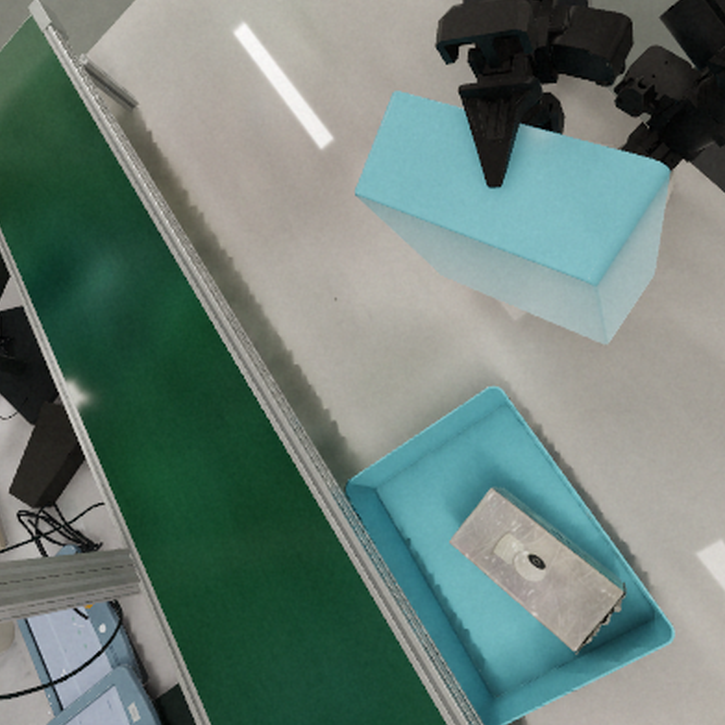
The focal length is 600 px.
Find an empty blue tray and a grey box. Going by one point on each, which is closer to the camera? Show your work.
Empty blue tray: pixel (587, 233), depth ≈ 44.1 cm
Grey box: pixel (522, 540), depth ≈ 67.4 cm
Comparison: 44.1 < 67.4
Answer: empty blue tray
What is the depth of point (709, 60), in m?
0.501
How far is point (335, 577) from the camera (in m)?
0.674
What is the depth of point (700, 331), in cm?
71.9
